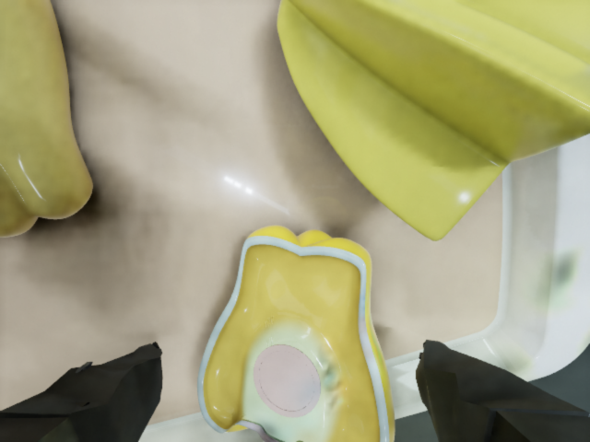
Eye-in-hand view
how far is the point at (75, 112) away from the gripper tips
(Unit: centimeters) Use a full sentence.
The Euclidean distance from the gripper fingertips to the point at (75, 112) is 7.5 cm.

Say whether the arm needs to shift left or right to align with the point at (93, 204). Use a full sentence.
With respect to the fingers, the point at (93, 204) is located on the left.

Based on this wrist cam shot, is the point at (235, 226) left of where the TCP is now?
yes

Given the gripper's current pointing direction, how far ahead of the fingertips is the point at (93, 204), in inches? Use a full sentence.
Only counting the approach direction, the point at (93, 204) is forward of the fingertip plane by 0.5 in.

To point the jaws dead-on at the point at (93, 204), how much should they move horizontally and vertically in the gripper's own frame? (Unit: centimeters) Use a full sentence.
Aligning the claw with the point at (93, 204) in the gripper's own frame takes 4.8 cm to the left and 3.5 cm up.

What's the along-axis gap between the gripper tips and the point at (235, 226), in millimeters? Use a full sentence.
The forward offset of the point at (235, 226) from the gripper's fingertips along the gripper's axis is 13 mm.

